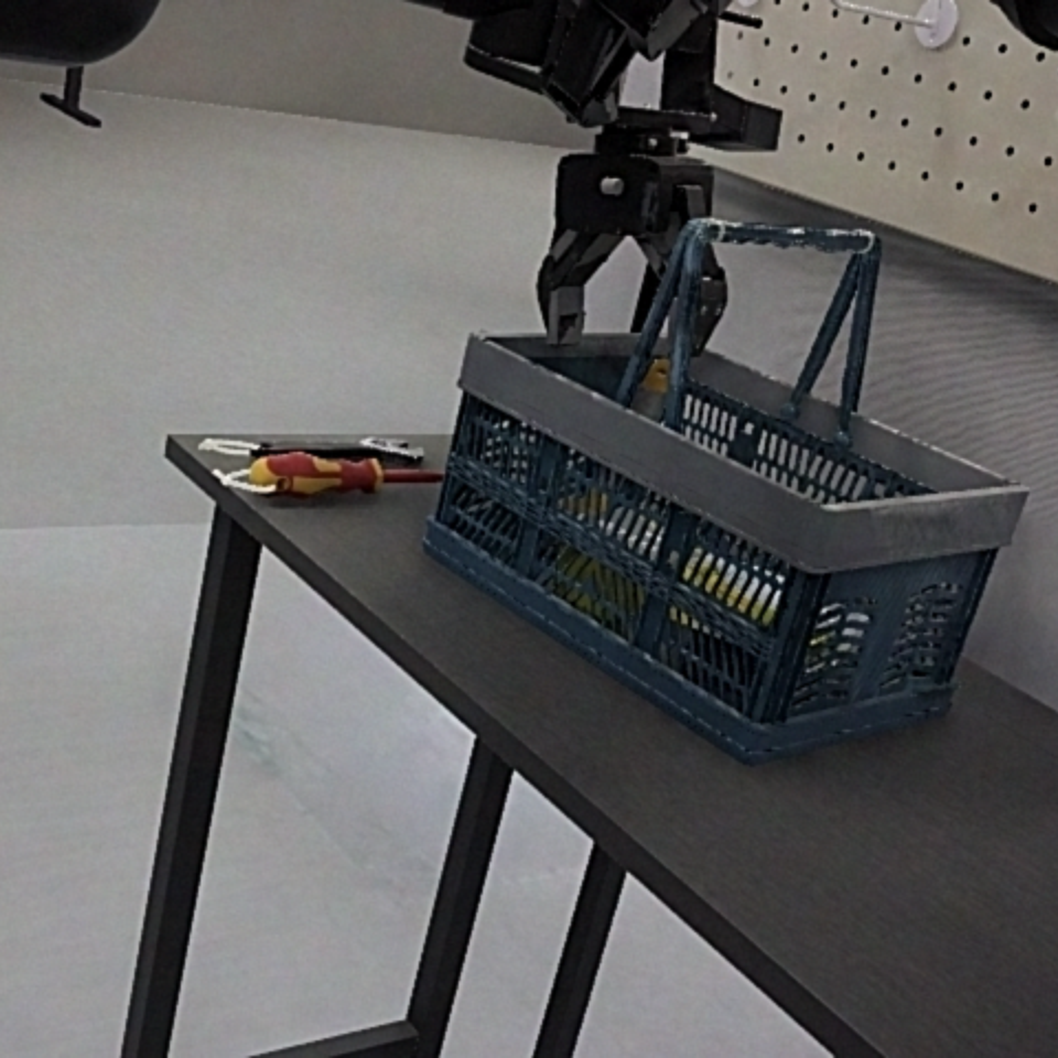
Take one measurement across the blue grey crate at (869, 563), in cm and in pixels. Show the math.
Physical size ≈ 31.4 cm
Opposite edges: (608, 674), (879, 266)
Apparent size = √((879 − 608)² + (674 − 266)²) = 490 px
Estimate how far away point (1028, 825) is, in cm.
88.1
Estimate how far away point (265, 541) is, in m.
1.081
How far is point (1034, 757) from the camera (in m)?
0.967
